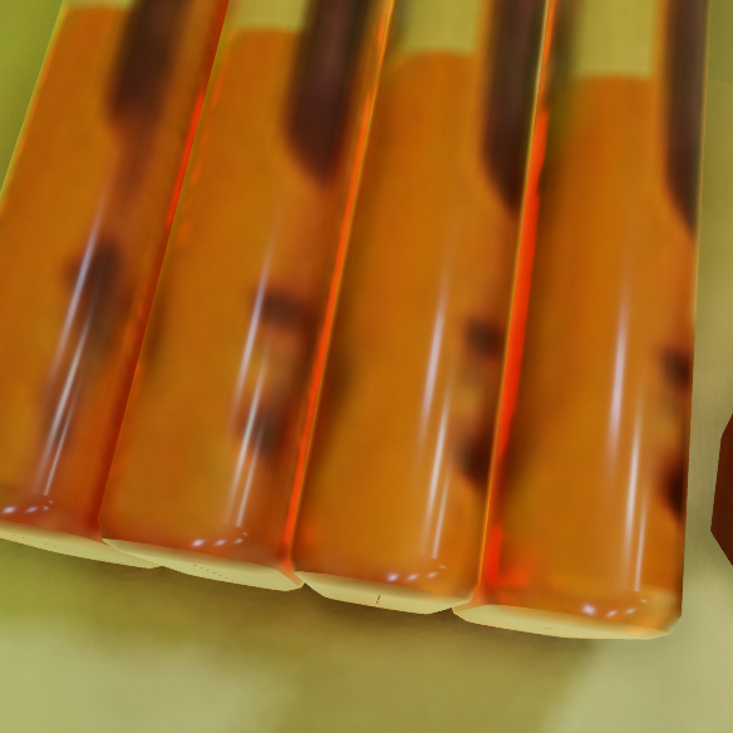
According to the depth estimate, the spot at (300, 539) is 6.5 centimeters from the camera.
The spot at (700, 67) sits 7.7 centimeters from the camera.
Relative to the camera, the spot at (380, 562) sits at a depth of 6.1 centimeters.
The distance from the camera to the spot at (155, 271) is 7.4 centimeters.
